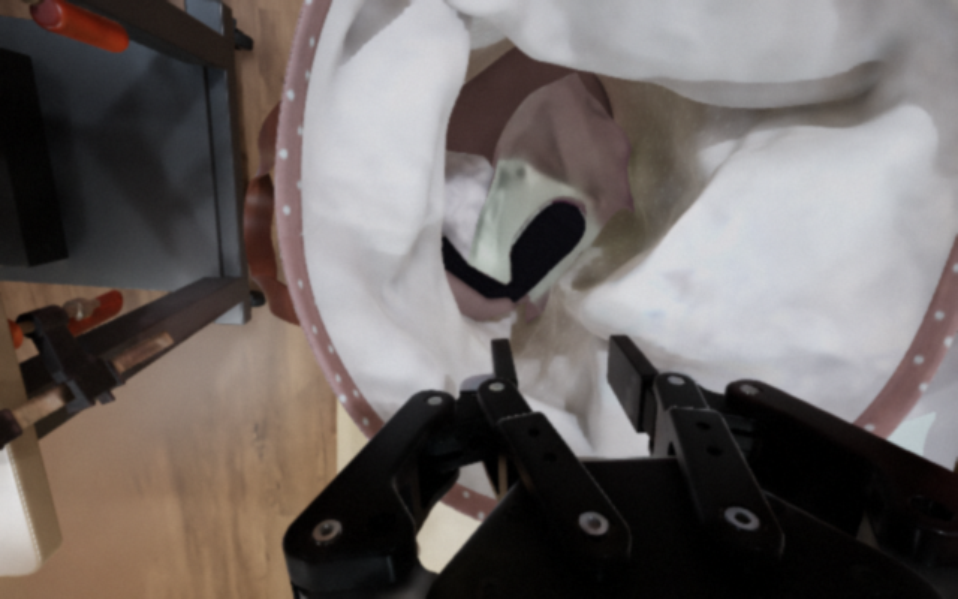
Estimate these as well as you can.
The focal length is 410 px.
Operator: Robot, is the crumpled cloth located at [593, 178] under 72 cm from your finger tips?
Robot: yes
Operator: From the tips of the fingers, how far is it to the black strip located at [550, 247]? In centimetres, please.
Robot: 36.7 cm
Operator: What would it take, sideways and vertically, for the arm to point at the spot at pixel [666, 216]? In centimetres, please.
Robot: 16.6 cm right, 2.9 cm up
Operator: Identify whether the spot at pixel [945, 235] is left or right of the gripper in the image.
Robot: right
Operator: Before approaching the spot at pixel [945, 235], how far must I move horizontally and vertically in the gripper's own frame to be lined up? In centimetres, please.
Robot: 22.6 cm right, 4.0 cm up
